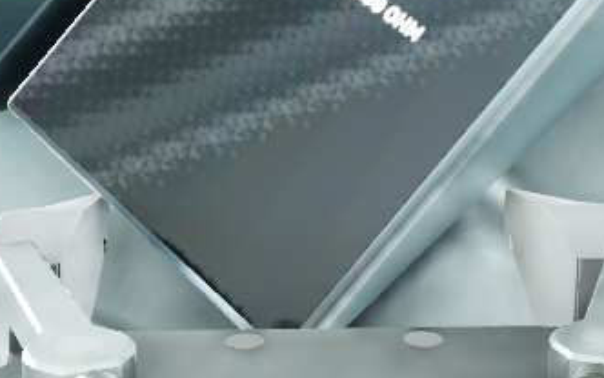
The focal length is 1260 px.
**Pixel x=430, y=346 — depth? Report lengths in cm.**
Its depth is about 14.1 centimeters.

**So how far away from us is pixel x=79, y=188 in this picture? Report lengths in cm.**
Around 24.6 centimeters.

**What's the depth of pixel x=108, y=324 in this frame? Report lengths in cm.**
That's 23.2 centimeters.

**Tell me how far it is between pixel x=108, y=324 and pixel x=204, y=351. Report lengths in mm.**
I'd say 97 millimeters.

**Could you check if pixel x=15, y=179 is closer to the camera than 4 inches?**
Nope

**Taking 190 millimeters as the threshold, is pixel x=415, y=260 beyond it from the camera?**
Yep

